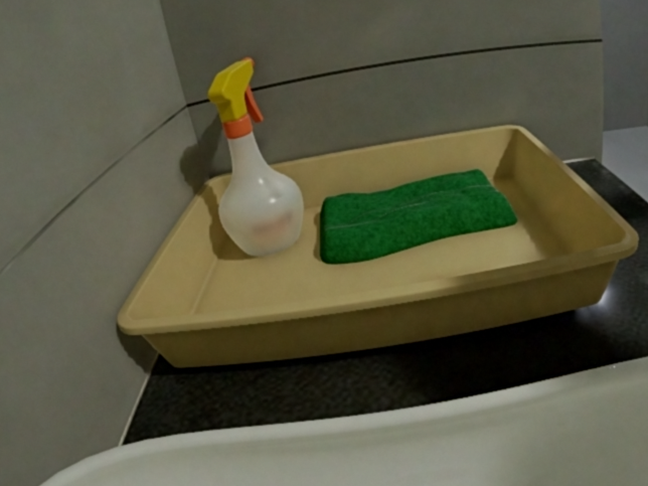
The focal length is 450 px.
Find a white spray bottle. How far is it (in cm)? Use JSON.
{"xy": [269, 199], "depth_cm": 45.3}
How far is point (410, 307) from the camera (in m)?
0.305
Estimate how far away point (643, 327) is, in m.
0.292
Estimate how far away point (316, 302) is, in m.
0.292
